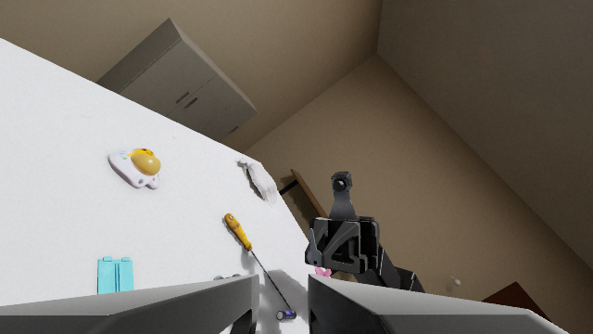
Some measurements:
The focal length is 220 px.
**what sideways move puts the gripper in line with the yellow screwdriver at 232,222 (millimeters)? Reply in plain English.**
To be in line with the yellow screwdriver at 232,222, the fingertips should slide 114 mm left.

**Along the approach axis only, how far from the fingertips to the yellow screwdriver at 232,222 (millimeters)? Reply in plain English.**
Along where the gripper points, the separation between its tips and the yellow screwdriver at 232,222 is 322 mm.

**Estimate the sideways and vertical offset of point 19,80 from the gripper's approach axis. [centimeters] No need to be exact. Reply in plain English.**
In the gripper's frame, pointing the fingers straight at point 19,80 calls for a shift of 30 cm left and 15 cm up.

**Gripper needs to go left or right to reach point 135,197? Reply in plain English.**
To grasp point 135,197, the jaws have to slide left.

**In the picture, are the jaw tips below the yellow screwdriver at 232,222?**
Yes.

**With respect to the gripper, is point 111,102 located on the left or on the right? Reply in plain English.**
In the photo, point 111,102 is found to the left of the gripper.

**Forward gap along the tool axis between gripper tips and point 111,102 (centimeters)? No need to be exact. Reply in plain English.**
The approach-axis offset between the TCP and point 111,102 is 26 cm.

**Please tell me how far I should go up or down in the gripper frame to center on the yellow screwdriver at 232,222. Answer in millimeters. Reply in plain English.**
The up/down offset of the yellow screwdriver at 232,222 from the tool axis, in the tool frame, is 44 mm down.

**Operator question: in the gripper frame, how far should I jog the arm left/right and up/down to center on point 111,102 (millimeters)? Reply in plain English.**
The sideways and vertical offset from the gripper's axis to point 111,102 is 289 mm left and 159 mm up.

